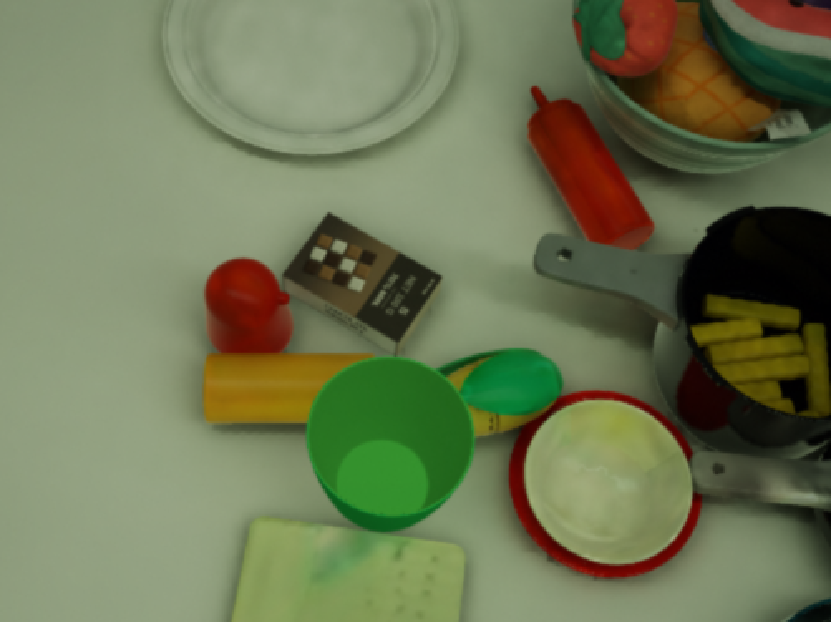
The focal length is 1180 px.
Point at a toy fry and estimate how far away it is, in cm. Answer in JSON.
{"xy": [778, 374], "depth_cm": 63.1}
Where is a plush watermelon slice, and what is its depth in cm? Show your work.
Position in the image: (768, 58)
Edges: (784, 99), (803, 3)
Size in pixels = √((803 - 784)² + (99 - 3)²) = 98 px
Real size ≈ 4.9 cm
Depth = focal length × real size / size in pixels = 1180 × 4.9 / 98 = 59.0 cm
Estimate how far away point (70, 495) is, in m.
0.603
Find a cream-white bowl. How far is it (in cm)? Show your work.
Position in the image: (588, 500)
Edges: (524, 481), (691, 481)
Size in pixels = 691 - 524 = 167 px
Real size ≈ 8.1 cm
Depth = focal length × real size / size in pixels = 1180 × 8.1 / 167 = 57.2 cm
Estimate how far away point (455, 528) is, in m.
0.601
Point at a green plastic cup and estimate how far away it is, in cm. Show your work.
Position in the image: (413, 417)
Edges: (328, 380), (447, 499)
Size in pixels = √((447 - 328)² + (499 - 380)²) = 168 px
Real size ≈ 8.2 cm
Depth = focal length × real size / size in pixels = 1180 × 8.2 / 168 = 57.6 cm
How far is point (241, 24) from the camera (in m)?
0.733
